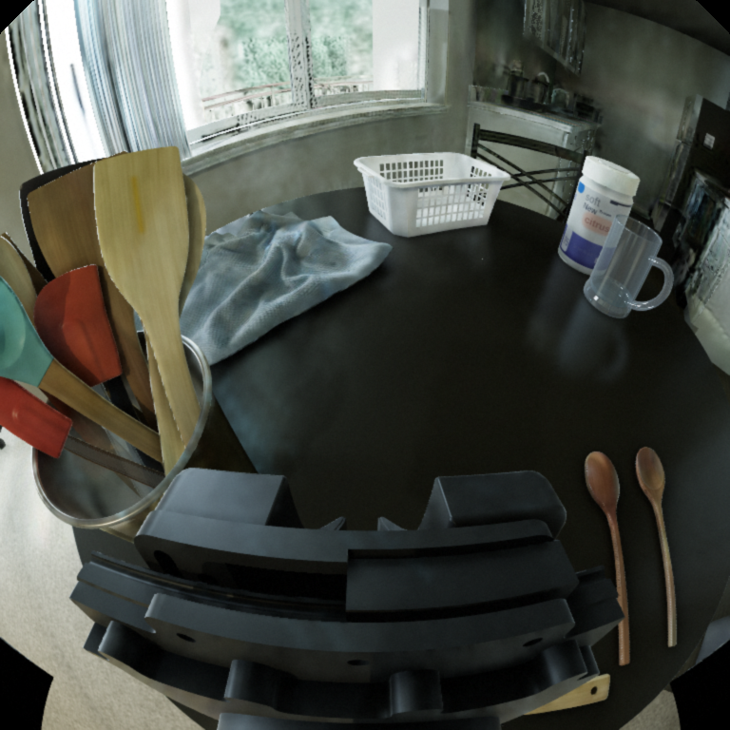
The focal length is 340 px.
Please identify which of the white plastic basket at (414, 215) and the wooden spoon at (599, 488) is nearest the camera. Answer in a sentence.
The nearer one is the wooden spoon.
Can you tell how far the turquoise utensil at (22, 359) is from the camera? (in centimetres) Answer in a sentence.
The turquoise utensil at (22, 359) sits about 13.2 cm away.
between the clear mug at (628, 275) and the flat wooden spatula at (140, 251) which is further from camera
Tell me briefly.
Farther: the clear mug
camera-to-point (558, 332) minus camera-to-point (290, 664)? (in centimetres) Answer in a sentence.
Point (558, 332) sits 40.0 cm further back.
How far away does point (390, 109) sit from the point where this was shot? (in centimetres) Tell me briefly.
Depth: 115.3 cm.
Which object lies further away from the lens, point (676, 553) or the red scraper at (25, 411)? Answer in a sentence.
I think point (676, 553).
